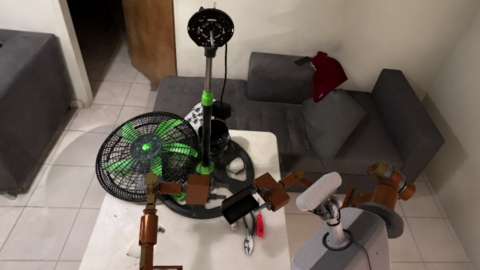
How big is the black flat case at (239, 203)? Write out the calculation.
True size ≈ 14.9 cm
Endpoints: (222, 215), (252, 196)
Size in the image = √((252 - 222)² + (215 - 196)²) = 36 px
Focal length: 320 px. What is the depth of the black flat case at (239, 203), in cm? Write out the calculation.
Depth = focal length × true size / size in the image = 320 × 14.9 / 36 = 132.4 cm
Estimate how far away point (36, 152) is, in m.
2.31
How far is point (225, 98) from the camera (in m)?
2.57
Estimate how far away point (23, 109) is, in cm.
210.7
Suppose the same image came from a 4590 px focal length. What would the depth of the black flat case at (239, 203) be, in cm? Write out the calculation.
Depth = focal length × true size / size in the image = 4590 × 14.9 / 36 = 1899.8 cm
